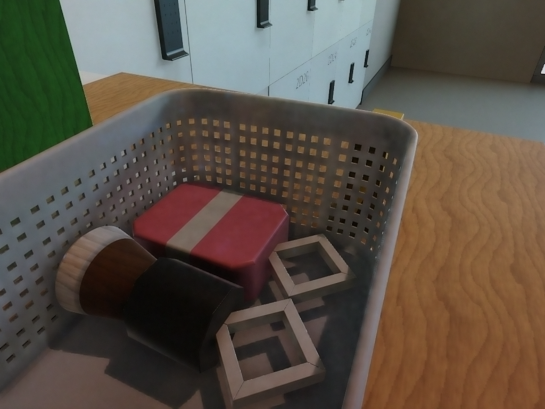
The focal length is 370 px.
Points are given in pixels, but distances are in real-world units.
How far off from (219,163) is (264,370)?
88 mm

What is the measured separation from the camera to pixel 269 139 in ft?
0.494

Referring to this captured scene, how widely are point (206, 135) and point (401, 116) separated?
139mm

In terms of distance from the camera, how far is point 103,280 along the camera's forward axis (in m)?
0.110

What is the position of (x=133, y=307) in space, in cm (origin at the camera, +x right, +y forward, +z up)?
(-3.9, 10.5, -2.9)

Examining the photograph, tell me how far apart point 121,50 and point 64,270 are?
561 millimetres

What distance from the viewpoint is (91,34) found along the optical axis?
0.522 m

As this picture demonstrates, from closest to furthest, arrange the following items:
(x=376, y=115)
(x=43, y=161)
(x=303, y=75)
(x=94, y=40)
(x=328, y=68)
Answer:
1. (x=43, y=161)
2. (x=376, y=115)
3. (x=94, y=40)
4. (x=303, y=75)
5. (x=328, y=68)

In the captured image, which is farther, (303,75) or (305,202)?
(303,75)

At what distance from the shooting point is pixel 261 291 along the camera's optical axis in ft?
0.455

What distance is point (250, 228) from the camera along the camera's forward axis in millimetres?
137

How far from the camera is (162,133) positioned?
0.491 ft

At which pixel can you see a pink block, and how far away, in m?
(191, 229), 0.135 m

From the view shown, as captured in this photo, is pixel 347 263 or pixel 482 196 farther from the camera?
pixel 482 196

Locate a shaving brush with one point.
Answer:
[168,291]

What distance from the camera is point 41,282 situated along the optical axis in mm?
110

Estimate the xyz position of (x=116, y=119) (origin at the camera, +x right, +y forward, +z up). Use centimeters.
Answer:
(-5.2, 12.5, 2.9)

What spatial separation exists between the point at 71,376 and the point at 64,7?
1.706 ft

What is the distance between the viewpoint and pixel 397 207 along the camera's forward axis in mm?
83
